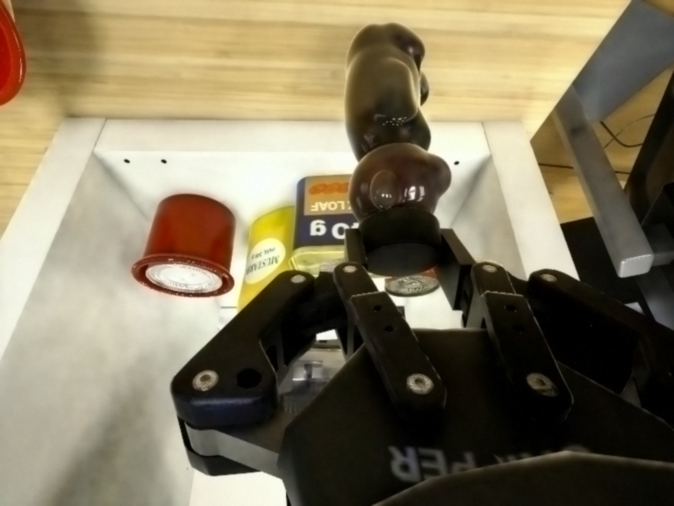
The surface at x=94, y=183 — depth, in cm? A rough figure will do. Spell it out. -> twenty-nine centimetres
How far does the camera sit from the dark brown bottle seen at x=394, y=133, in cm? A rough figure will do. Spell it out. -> seventeen centimetres
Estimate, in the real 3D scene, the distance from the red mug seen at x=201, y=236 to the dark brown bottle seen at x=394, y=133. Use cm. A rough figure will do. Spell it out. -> twenty-two centimetres
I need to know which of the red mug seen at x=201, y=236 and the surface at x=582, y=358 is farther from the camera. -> the red mug seen at x=201, y=236
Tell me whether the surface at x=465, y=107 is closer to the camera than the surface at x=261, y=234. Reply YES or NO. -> YES
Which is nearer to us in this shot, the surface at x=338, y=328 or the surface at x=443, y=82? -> the surface at x=338, y=328
